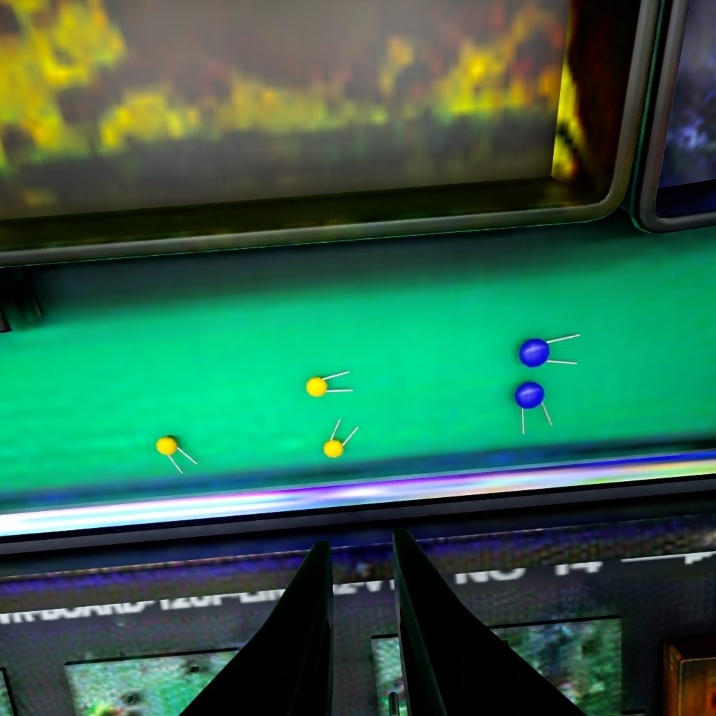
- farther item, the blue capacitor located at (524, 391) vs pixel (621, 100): The blue capacitor located at (524, 391).
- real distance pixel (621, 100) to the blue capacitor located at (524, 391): 61 millimeters.
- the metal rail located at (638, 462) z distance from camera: 126 millimeters.
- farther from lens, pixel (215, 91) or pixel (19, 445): Pixel (19, 445).
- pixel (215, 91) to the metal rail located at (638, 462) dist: 127 millimeters.
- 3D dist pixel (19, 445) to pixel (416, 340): 100 millimeters.
